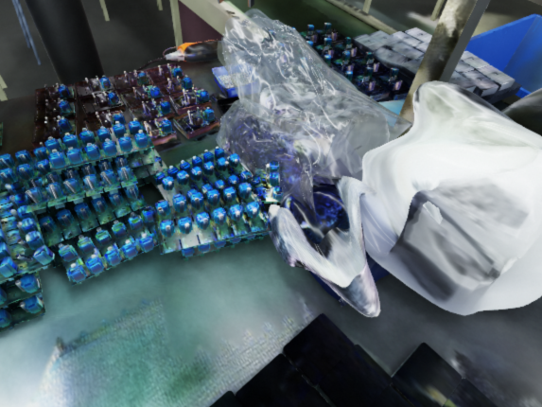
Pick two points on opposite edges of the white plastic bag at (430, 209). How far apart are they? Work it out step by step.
Physical size ≈ 35.2 cm
Opposite edges: (380, 146), (510, 308)
Size in pixels = √((510 - 380)² + (308 - 146)²) = 208 px
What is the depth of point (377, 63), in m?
1.046
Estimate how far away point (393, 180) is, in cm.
58.3
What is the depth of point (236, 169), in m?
0.755
